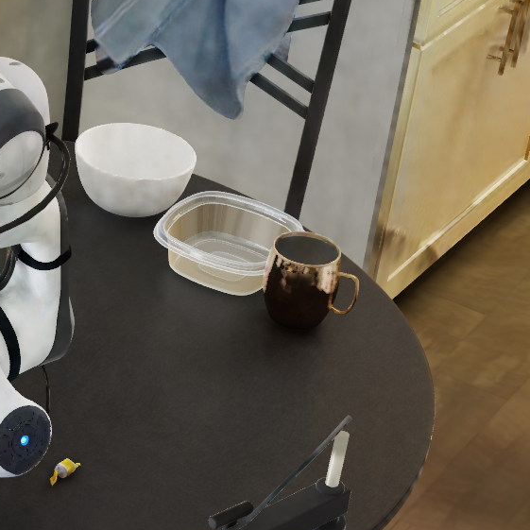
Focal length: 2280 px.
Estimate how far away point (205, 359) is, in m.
2.759
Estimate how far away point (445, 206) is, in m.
4.252
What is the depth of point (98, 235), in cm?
298.3
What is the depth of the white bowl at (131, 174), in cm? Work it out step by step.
Physical size ~ 15.2 cm
Opposite edges: (77, 170), (192, 170)
Size in the image = 192 - 77 = 115 px
Distance from the camera = focal length * physical size / size in the image = 2280 * 15.2 / 115 = 301.4 cm
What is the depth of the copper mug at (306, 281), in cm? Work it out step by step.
Physical size ~ 11.9 cm
Opposite edges: (262, 281), (359, 281)
Size in the image = 359 - 262 = 97 px
Distance from the camera = focal length * physical size / size in the image = 2280 * 11.9 / 97 = 279.7 cm
